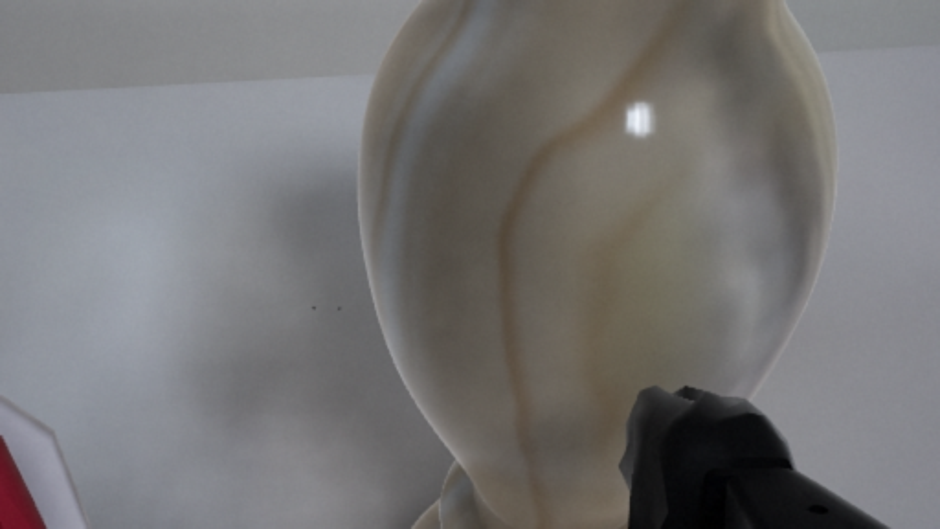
Query: Quick check: the spot at pixel column 872, row 285 or the spot at pixel column 896, row 476, which is closer to the claw?
Result: Of the spot at pixel column 872, row 285 and the spot at pixel column 896, row 476, the manipulator's fingertips sit nearer to the spot at pixel column 896, row 476.
Query: Tell me if the tool tip is pointed at the spot at pixel column 397, row 45 with no more than 2cm of miss. Reply YES or NO.
Result: NO
Query: How far to go forward till I'm level with the spot at pixel column 397, row 45? No need to be exact.
Result: The approach depth from the fingertips to the spot at pixel column 397, row 45 is about 5cm.
